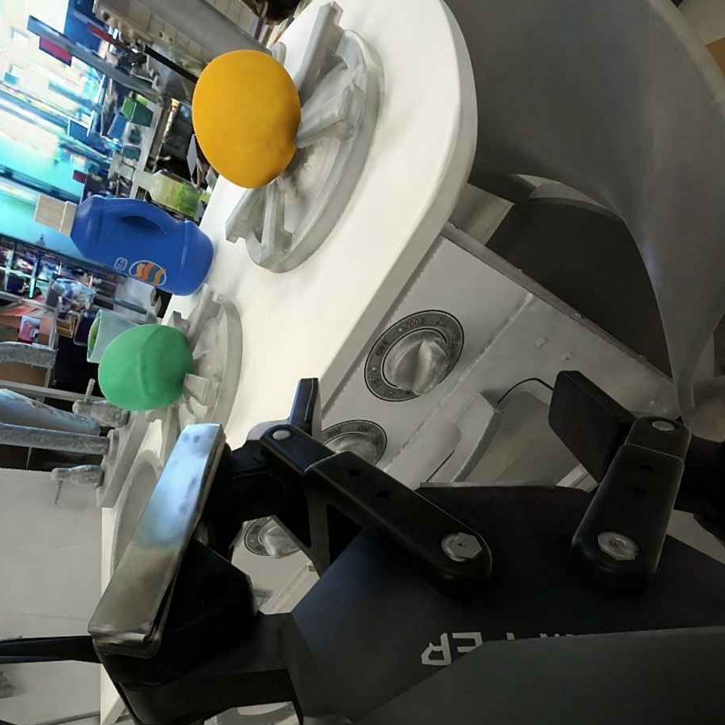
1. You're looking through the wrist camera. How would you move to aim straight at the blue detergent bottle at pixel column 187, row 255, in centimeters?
Roughly 16.2 cm left and 1.3 cm up.
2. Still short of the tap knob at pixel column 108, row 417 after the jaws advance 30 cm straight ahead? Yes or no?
no
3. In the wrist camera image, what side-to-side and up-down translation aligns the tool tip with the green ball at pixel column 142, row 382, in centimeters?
I'd say 16.5 cm left and 4.9 cm down.
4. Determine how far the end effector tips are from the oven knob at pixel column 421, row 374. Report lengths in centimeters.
5.5 cm away.
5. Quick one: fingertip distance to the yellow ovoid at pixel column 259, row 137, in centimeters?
Close to 15.5 cm.
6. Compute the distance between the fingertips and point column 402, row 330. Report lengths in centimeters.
About 5.8 cm straight-line.
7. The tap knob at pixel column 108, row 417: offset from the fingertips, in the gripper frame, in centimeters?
Using the gripper's own axes, the move from the fingertips to the tap knob at pixel column 108, row 417 is 27.3 cm left, 14.7 cm down and 23.2 cm forward.
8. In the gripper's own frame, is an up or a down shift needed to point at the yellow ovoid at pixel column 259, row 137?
In the tool frame, pointing straight at the yellow ovoid at pixel column 259, row 137 requires the gripper to move up.
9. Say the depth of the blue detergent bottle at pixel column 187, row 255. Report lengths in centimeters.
The camera is 35.7 cm from the blue detergent bottle at pixel column 187, row 255.
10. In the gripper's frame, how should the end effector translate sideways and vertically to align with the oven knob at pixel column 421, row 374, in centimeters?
The sideways and vertical offset from the gripper's axis to the oven knob at pixel column 421, row 374 is 0.5 cm right and 1.9 cm down.
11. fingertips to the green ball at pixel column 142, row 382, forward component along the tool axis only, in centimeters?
Roughly 10.4 cm ahead of the tips.
